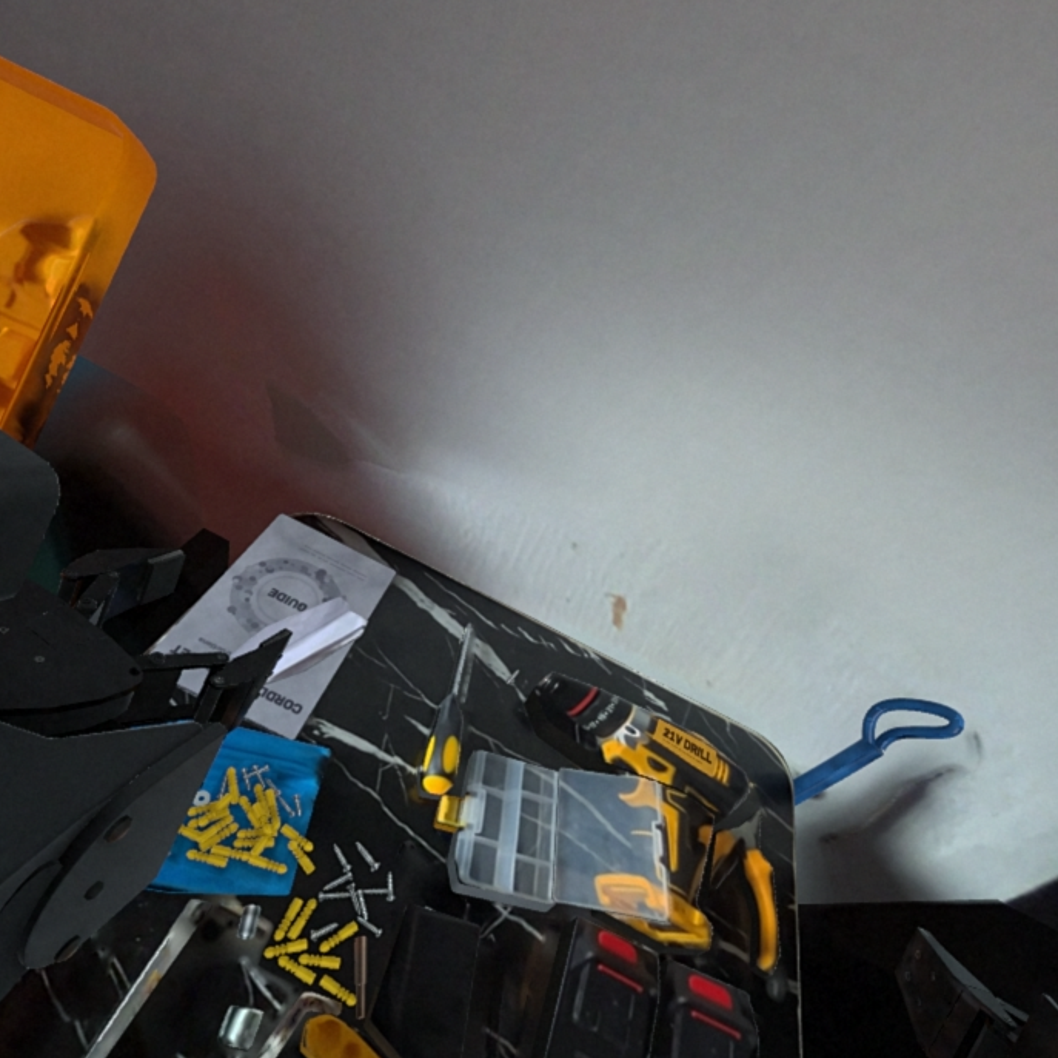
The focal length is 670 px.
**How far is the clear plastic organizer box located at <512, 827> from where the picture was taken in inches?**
around 18.4 in

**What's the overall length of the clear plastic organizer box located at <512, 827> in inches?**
around 6.6 in

